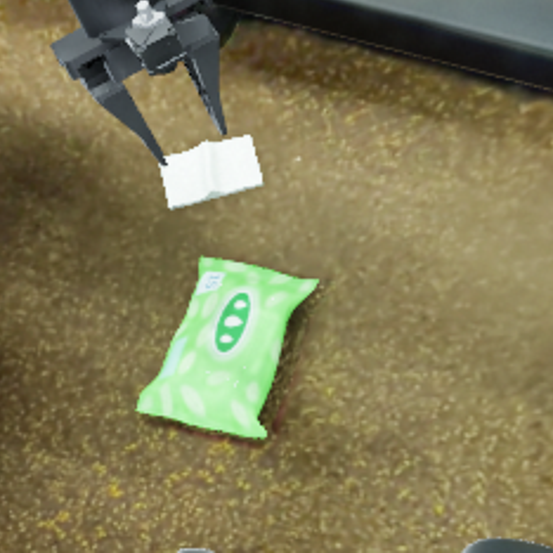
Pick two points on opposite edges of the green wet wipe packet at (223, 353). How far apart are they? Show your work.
Actual size ≈ 13.3 cm
Edges: (199, 427), (254, 264)
Size in pixels = √((254 − 199)² + (427 − 264)²) = 172 px
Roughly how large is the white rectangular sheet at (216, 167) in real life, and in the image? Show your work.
Actual size ≈ 7.6 cm
Edges: (163, 182), (255, 157)
Size in pixels = √((255 − 163)² + (182 − 157)²) = 95 px
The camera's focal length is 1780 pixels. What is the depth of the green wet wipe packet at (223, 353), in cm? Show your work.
Distance = focal length × actual size ÷ size in pixels = 1780 × 13.3 ÷ 172 = 137.6 cm
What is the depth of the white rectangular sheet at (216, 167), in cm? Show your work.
Distance = focal length × actual size ÷ size in pixels = 1780 × 7.6 ÷ 95 = 142.4 cm
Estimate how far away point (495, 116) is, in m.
1.386
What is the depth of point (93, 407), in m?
1.313
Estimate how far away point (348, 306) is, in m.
1.313
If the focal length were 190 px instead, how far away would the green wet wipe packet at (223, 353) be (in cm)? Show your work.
Distance = focal length × actual size ÷ size in pixels = 190 × 13.3 ÷ 172 = 14.7 cm
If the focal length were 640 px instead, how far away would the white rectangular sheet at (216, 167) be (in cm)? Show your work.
Distance = focal length × actual size ÷ size in pixels = 640 × 7.6 ÷ 95 = 51.2 cm
